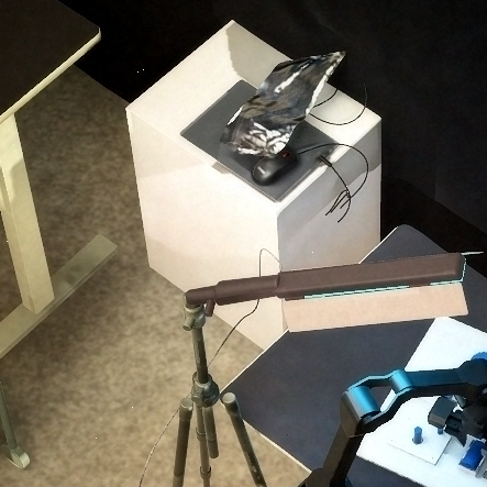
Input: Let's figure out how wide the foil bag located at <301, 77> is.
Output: 0.13 meters
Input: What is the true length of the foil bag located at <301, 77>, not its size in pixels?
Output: 0.29 meters
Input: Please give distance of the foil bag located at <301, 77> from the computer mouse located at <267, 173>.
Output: 0.25 meters
